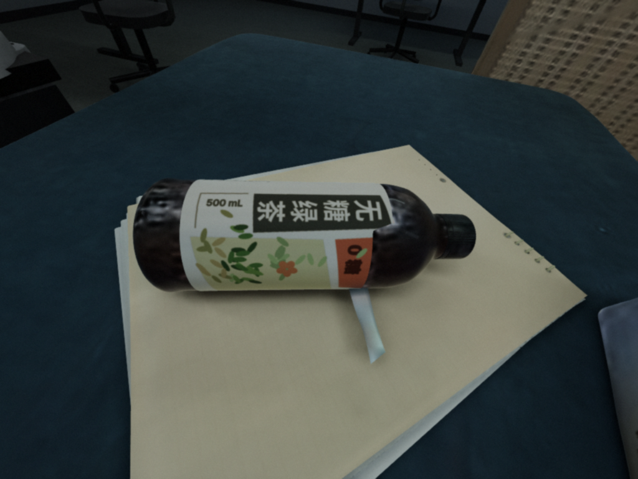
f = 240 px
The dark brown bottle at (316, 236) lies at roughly 116 mm from the camera.
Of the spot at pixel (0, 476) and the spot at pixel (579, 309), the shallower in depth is the spot at pixel (0, 476).
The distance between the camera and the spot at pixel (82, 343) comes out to 136 mm.
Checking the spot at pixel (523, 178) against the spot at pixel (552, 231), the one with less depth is the spot at pixel (552, 231).
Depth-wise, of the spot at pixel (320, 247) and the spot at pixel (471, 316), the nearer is the spot at pixel (320, 247).
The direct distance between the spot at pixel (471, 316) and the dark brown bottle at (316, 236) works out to 124 mm.
